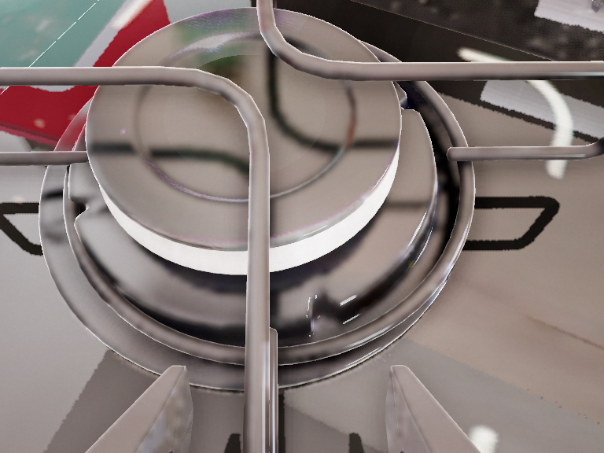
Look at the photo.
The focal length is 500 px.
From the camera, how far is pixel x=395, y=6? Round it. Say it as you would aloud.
twenty-three centimetres

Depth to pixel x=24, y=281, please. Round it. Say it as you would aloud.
sixteen centimetres

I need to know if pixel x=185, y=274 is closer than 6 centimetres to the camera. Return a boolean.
false

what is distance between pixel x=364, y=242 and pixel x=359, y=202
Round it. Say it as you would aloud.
two centimetres

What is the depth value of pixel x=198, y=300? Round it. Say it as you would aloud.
fourteen centimetres

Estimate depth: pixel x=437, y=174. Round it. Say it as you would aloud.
seventeen centimetres

